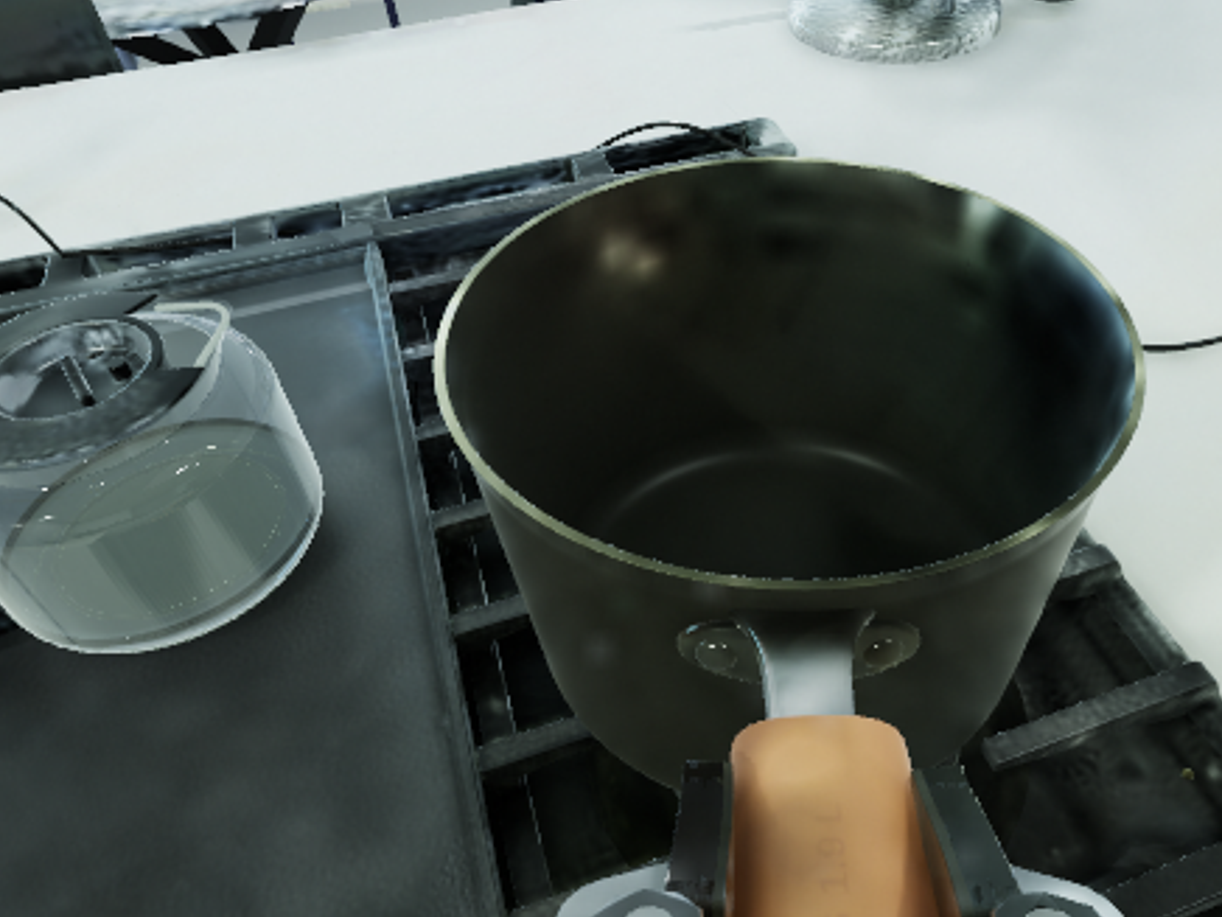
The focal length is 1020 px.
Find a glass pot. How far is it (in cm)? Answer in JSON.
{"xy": [110, 522], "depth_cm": 33.6}
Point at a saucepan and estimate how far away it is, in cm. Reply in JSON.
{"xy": [716, 388], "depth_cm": 35.9}
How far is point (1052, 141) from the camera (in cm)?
71.1
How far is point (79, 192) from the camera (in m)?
0.693
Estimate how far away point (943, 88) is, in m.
0.775
